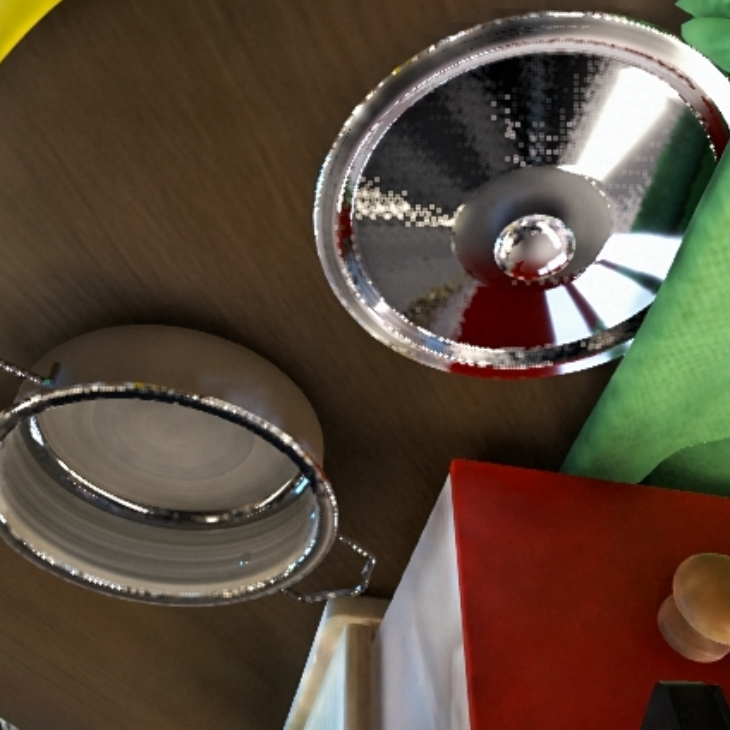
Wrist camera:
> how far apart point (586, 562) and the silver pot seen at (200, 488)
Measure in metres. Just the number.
0.120
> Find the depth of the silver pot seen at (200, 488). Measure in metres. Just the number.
0.277
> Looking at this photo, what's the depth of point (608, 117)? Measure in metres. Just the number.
0.183
